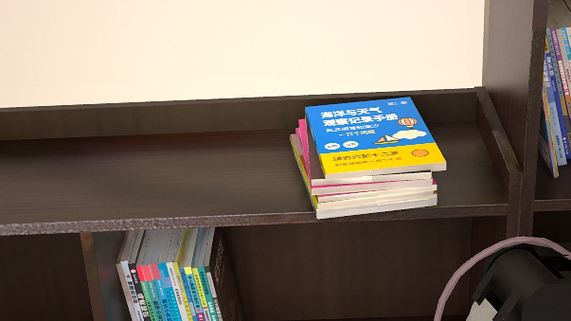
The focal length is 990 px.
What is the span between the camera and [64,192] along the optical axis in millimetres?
1464

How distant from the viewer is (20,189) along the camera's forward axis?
4.855 ft

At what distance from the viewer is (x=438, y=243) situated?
1719mm

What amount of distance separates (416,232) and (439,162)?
0.39 metres

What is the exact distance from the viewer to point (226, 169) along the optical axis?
150.3 cm

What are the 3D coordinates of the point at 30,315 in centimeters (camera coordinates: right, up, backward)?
(-46.2, -28.2, -180.0)

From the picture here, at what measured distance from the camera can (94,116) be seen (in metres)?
1.62

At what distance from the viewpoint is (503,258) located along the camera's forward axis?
1109 millimetres

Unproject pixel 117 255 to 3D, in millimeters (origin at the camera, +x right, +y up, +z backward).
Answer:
(-263, -148, -1555)

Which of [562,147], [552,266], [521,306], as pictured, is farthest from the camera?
[562,147]

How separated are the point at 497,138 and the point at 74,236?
75.1cm

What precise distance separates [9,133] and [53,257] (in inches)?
9.54

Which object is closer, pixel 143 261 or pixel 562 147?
pixel 562 147

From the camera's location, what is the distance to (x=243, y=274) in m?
1.75

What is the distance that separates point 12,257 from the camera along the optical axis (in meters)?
1.75

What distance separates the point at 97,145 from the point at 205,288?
0.29 metres

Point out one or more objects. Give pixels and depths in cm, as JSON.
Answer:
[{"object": "teal book", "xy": [147, 271], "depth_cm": 154.6}, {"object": "dark brown book", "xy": [219, 269], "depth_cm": 162.7}, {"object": "blue yellow book", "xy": [396, 139], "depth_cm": 141.4}, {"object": "pink book", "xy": [404, 185], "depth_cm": 134.2}]

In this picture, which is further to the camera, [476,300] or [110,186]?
[110,186]
